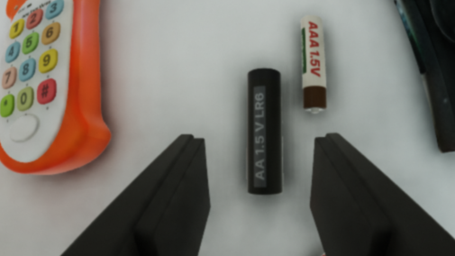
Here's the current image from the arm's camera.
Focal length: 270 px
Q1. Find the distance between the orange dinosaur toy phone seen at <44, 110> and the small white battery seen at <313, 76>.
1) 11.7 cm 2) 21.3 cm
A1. 1

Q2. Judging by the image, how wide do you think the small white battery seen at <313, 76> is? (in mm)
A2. 10 mm

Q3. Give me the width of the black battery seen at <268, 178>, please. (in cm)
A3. 1.3 cm

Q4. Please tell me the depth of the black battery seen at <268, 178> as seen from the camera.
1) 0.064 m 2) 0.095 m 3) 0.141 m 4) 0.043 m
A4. 2

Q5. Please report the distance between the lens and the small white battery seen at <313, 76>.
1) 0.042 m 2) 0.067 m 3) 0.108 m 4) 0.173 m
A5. 3

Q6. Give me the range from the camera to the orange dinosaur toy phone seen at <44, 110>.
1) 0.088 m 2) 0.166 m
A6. 1

